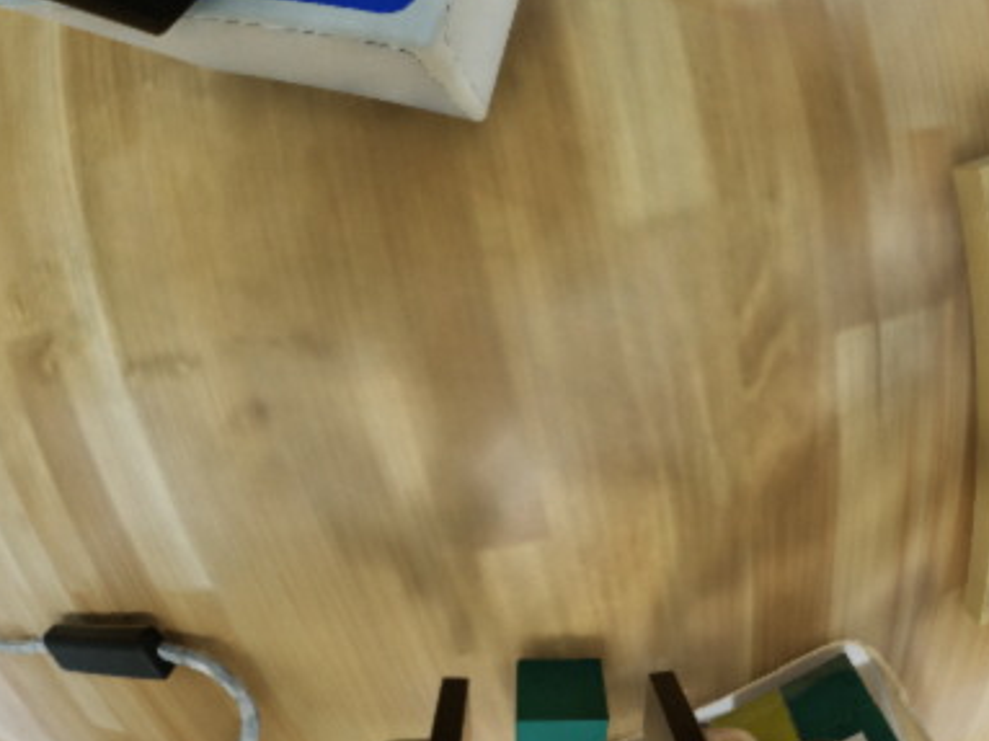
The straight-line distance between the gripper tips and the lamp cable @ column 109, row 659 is 15.7 cm.
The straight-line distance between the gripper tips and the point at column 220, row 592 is 10.7 cm.
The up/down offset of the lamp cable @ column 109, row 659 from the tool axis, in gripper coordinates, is 1.8 cm down.
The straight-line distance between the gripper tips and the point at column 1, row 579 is 23.3 cm.
